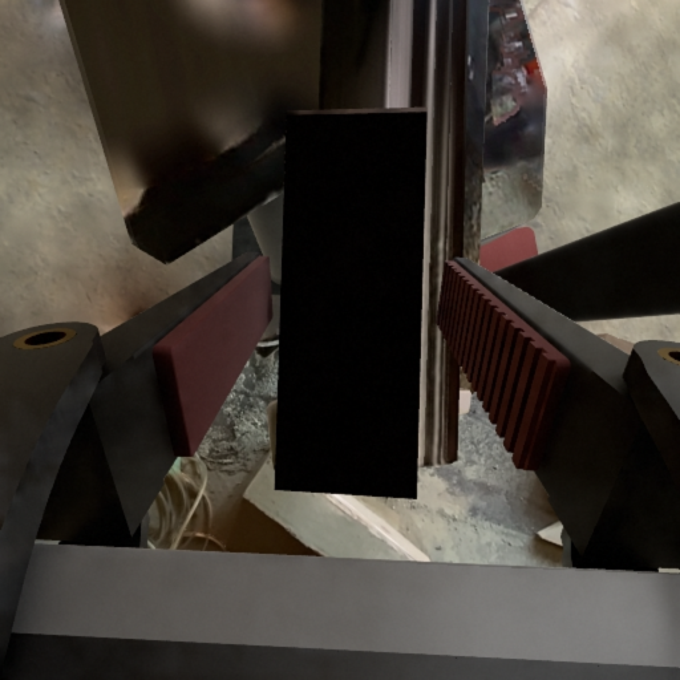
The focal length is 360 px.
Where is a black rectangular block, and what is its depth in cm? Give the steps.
Pixel: (328, 347)
Edges: (345, 495), (357, 109)
Span in the image = sqrt((357 - 345)^2 + (495 - 109)^2) = 386 px
Physical span: about 12.2 cm
Distance = focal length * physical span / span in the image = 360 * 12.2 / 386 = 11.4 cm
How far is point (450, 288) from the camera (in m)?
0.108
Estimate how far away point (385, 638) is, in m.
0.020
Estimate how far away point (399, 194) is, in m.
0.114
